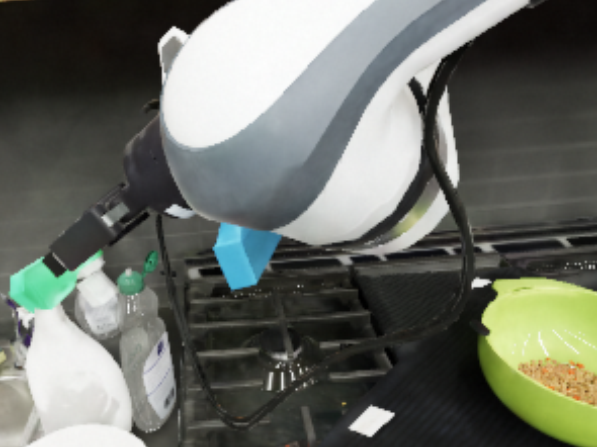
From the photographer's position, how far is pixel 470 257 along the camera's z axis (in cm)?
25.9

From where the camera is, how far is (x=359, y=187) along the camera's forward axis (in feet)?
0.698

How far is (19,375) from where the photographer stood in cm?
68.2

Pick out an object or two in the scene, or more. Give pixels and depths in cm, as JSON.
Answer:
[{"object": "white spray bottle", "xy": [83, 365], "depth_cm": 50.5}, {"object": "clear dish soap bottle", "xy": [150, 332], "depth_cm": 55.7}]

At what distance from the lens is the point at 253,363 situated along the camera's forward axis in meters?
0.655

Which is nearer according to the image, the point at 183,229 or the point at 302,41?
the point at 302,41

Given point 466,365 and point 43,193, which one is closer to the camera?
point 466,365

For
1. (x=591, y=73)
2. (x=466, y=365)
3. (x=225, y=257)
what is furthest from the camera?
(x=591, y=73)

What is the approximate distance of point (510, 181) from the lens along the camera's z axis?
34.61 inches

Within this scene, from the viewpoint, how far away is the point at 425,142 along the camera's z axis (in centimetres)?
23.3

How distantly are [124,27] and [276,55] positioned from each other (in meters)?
0.576

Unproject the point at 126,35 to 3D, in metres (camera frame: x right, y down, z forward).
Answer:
(-0.238, -0.256, 0.668)

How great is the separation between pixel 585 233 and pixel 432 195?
740mm

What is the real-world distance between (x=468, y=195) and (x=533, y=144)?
11.7cm

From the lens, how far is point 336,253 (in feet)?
2.718

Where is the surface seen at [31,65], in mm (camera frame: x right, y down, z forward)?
(-374, -221, 656)

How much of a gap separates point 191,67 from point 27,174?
0.643m

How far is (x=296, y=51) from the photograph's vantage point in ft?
0.580
